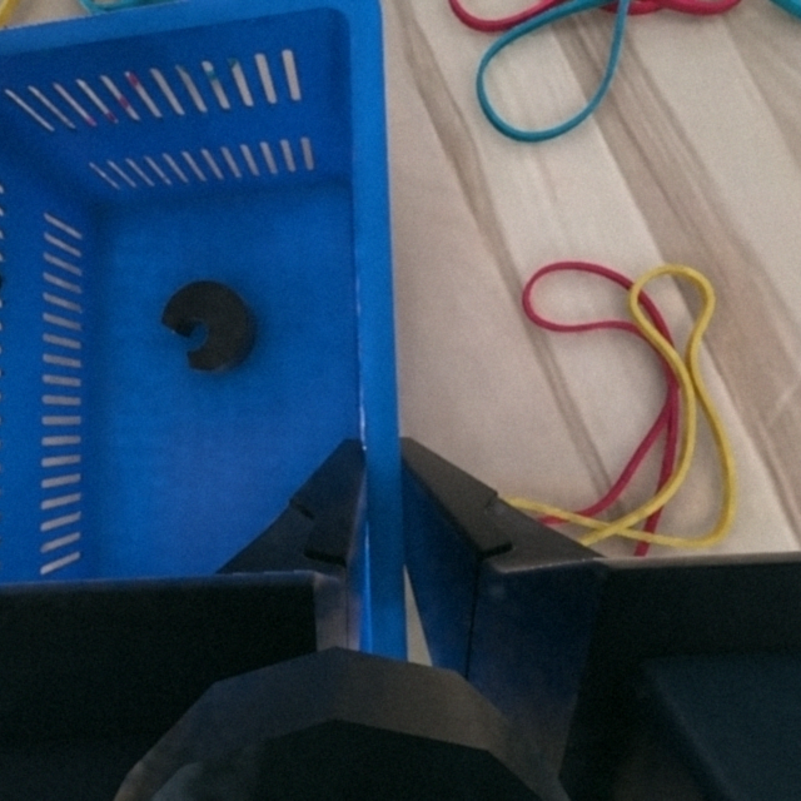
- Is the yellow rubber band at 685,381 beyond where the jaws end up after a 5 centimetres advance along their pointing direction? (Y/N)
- N.
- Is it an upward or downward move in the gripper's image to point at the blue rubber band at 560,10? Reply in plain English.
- Move the hand up.
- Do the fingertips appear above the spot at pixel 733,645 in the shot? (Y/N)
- Y.
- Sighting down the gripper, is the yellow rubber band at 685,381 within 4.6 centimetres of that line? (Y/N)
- N.
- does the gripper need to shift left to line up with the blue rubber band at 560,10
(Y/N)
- N.
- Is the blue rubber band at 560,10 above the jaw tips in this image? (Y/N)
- Y.
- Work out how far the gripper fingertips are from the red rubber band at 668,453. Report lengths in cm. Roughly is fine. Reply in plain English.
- approx 10 centimetres
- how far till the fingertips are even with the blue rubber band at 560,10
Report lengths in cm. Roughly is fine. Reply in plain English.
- The blue rubber band at 560,10 is 10 centimetres ahead.
